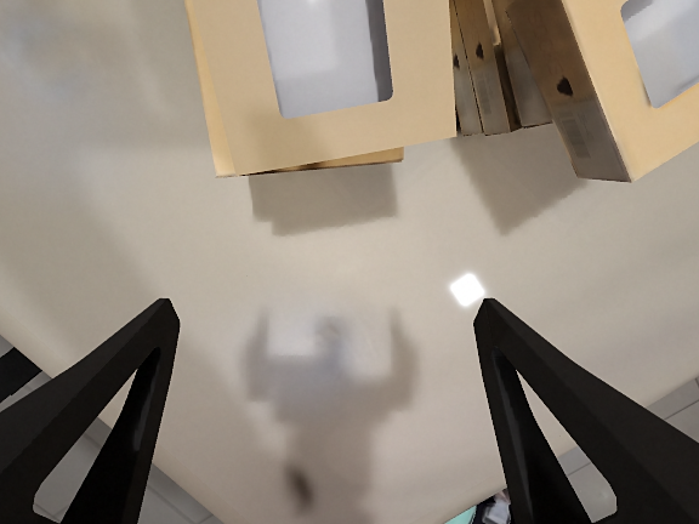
The spot at pixel (261, 347) has a depth from the camera of 33.3 cm.
In this photo, of the spot at pixel (407, 255) and the spot at pixel (456, 7), the more distant one is the spot at pixel (407, 255).
The 3D distance between the spot at pixel (456, 7) and the spot at pixel (276, 265) comes to 22.4 cm.
For the spot at pixel (195, 403) versus the spot at pixel (166, 12), closer to the camera is the spot at pixel (166, 12).
The distance from the camera to the spot at pixel (444, 53) is 14.7 cm.
The spot at pixel (195, 403) and the spot at pixel (261, 347) are 8.8 cm apart.
